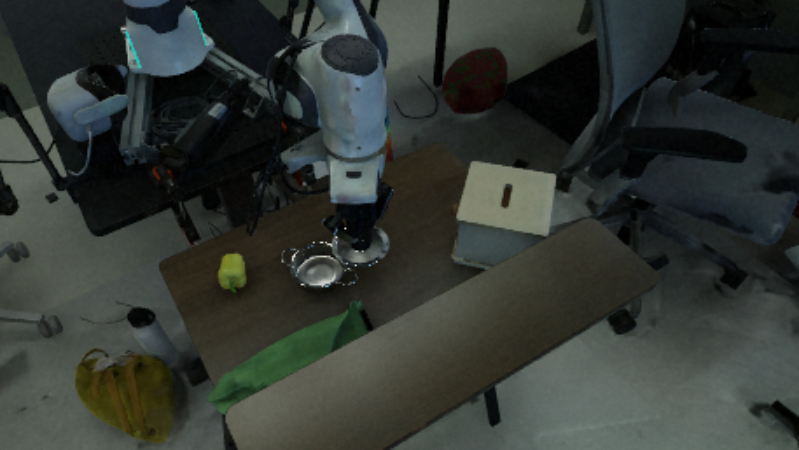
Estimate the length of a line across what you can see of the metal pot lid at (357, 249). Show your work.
True span ~ 9.5 cm
Edge pixels: (335, 255), (388, 241)
Span in the image = sqrt((388 - 335)**2 + (255 - 241)**2) = 55 px
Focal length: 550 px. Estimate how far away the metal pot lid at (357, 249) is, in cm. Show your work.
Depth = focal length * true span / span in the image = 550 * 9.5 / 55 = 95.0 cm
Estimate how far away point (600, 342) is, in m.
1.66
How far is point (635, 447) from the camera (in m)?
1.47
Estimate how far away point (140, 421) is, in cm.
146.6
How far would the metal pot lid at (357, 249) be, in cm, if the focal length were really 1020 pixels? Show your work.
Depth = focal length * true span / span in the image = 1020 * 9.5 / 55 = 176.2 cm
